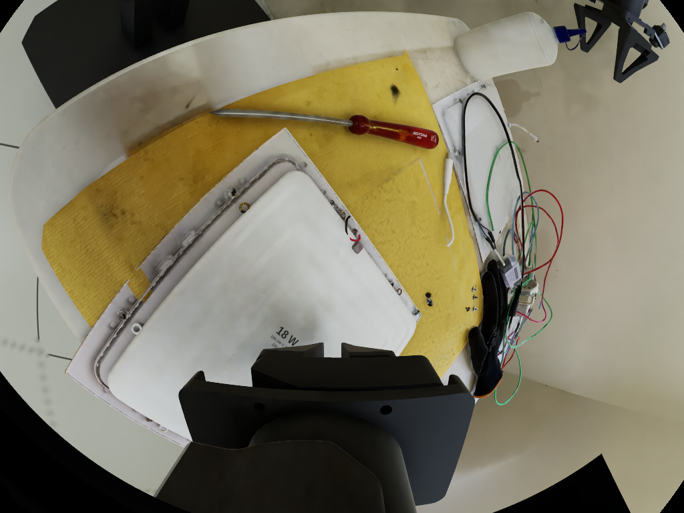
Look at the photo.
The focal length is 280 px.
Estimate the distance that separates the black work glove at (495, 289) and the black cable at (515, 302).
(a) 0.26 m
(b) 0.07 m
(c) 0.14 m
=> (b) 0.07 m
Between the red handled screwdriver at (414, 133) and the black work glove at (495, 289), which is further from where the shot was taken?
(a) the black work glove
(b) the red handled screwdriver
=> (a) the black work glove
Compute the norm of the vector from the red handled screwdriver at (414, 133) to the surface at (267, 343).
(a) 0.08 m
(b) 0.33 m
(c) 0.13 m
(d) 0.21 m
=> (d) 0.21 m
